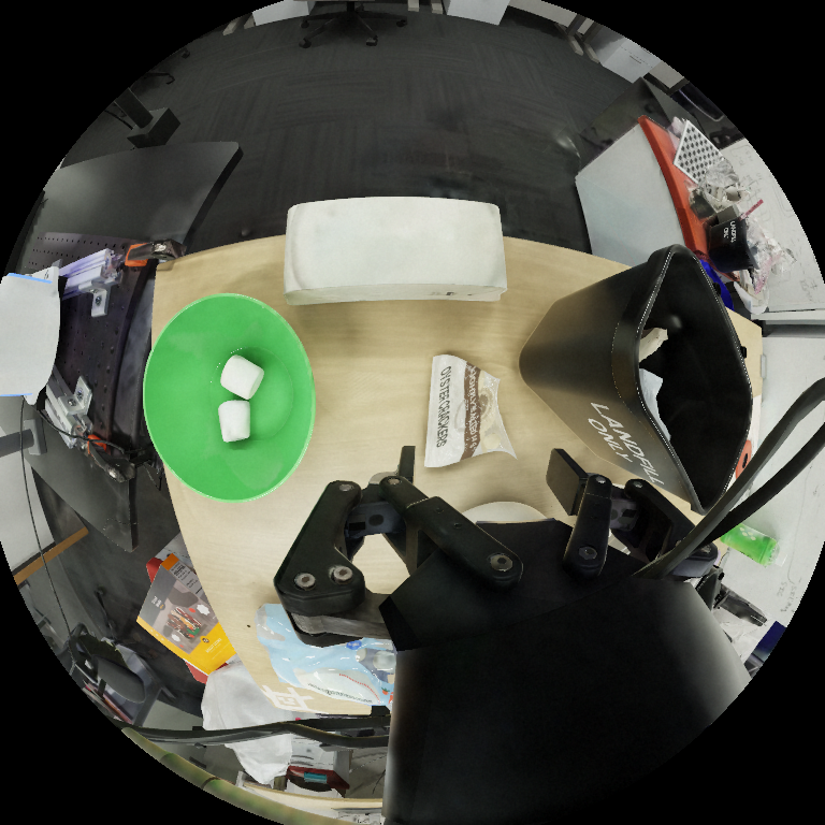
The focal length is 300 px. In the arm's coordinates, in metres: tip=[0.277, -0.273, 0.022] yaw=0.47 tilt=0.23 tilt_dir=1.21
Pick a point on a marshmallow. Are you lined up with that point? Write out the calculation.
Marshmallow: pixel (243, 379)
Going straight down, the gripper lands at: (445, 426)
Gap right in the image ≈ -0.174 m
Gap up in the image ≈ 0.041 m
Image right, in the arm's axes = (cos(yaw), sin(yaw)) = (cos(0.47), sin(0.47)) = (0.892, 0.453)
Image up, in the arm's axes = (-sin(yaw), cos(yaw)) = (-0.453, 0.892)
Move = gap right × image right + gap up × image up = -0.174 × (0.892, 0.453) + 0.041 × (-0.453, 0.892) = (-0.174, -0.042) m
Goal = tip + move = (0.277, -0.273) + (-0.174, -0.042) = (0.103, -0.315) m
Length of the move = √((-0.174)² + (-0.042)²) = 0.179 m
Lined up (within 0.02 m)? 0.179 ≥ 0.02, so no
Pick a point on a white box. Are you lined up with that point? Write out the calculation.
White box: pixel (394, 228)
Going straight down, the gripper lands at: (445, 426)
Gap right in the image ≈ -0.050 m
Gap up in the image ≈ 0.155 m
Image right, in the arm's axes = (cos(yaw), sin(yaw)) = (cos(0.47), sin(0.47)) = (0.892, 0.453)
Image up, in the arm's axes = (-sin(yaw), cos(yaw)) = (-0.453, 0.892)
Move = gap right × image right + gap up × image up = -0.050 × (0.892, 0.453) + 0.155 × (-0.453, 0.892) = (-0.115, 0.116) m
Goal = tip + move = (0.277, -0.273) + (-0.115, 0.116) = (0.162, -0.157) m
Length of the move = √((-0.115)² + 0.116²) = 0.163 m
Lined up (within 0.02 m)? 0.163 ≥ 0.02, so no
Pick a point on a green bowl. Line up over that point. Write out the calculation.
Green bowl: pixel (213, 472)
Going straight down, the gripper lands at: (445, 426)
Gap right in the image ≈ -0.204 m
Gap up in the image ≈ -0.035 m
Image right, in the arm's axes = (cos(yaw), sin(yaw)) = (cos(0.47), sin(0.47)) = (0.892, 0.453)
Image up, in the arm's axes = (-sin(yaw), cos(yaw)) = (-0.453, 0.892)
Move = gap right × image right + gap up × image up = -0.204 × (0.892, 0.453) + (-0.035) × (-0.453, 0.892) = (-0.166, -0.124) m
Goal = tip + move = (0.277, -0.273) + (-0.166, -0.124) = (0.111, -0.397) m
Length of the move = √((-0.166)² + (-0.124)²) = 0.207 m
Lined up before moving (within 0.02 m)? 0.207 ≥ 0.02, so no
